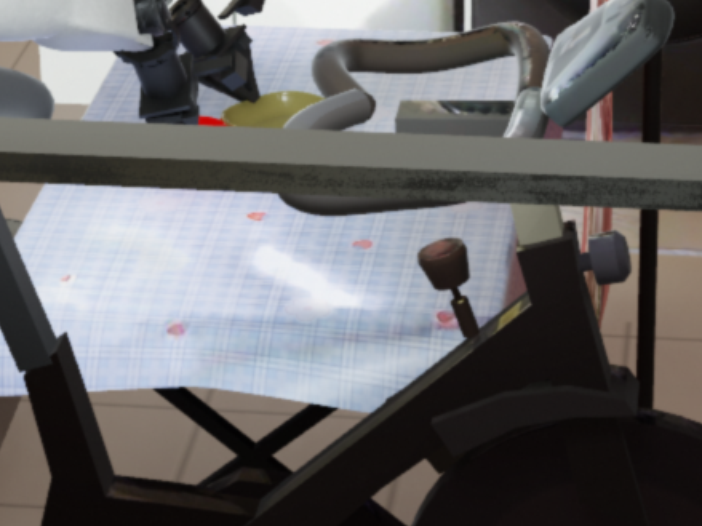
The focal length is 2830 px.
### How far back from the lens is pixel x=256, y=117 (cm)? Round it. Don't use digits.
Three hundred eighty centimetres.

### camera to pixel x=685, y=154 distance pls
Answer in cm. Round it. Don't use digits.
Two hundred forty-nine centimetres.

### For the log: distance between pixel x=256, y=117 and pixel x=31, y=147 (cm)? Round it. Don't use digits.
One hundred twenty-nine centimetres.

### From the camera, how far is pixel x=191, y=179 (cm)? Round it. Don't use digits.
Two hundred fifty-three centimetres.

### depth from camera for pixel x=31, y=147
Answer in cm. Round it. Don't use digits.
Two hundred fifty-two centimetres.

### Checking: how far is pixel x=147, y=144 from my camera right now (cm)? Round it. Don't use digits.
Two hundred fifty-two centimetres.

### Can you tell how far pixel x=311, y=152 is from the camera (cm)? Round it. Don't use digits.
Two hundred fifty centimetres.

